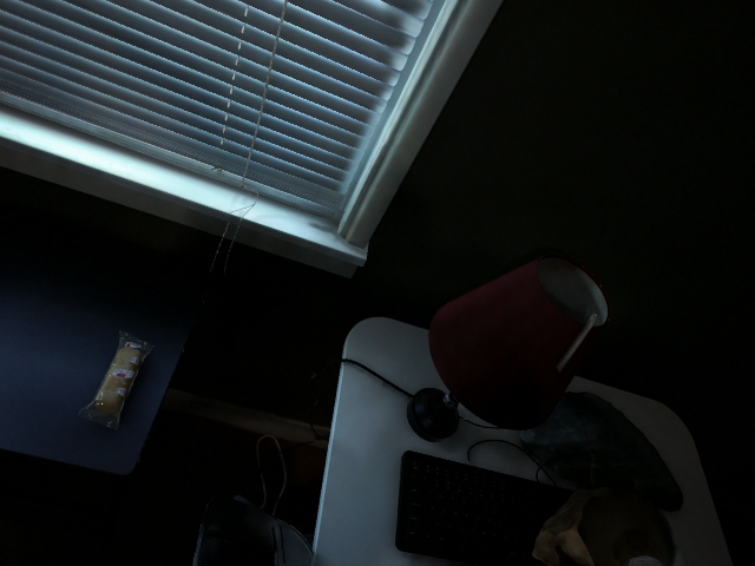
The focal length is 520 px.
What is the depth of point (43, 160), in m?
0.769
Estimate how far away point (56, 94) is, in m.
0.698
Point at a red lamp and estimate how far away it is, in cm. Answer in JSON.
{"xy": [493, 339], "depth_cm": 60.9}
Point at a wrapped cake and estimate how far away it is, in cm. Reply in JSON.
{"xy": [104, 402], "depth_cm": 71.4}
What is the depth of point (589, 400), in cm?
99.9
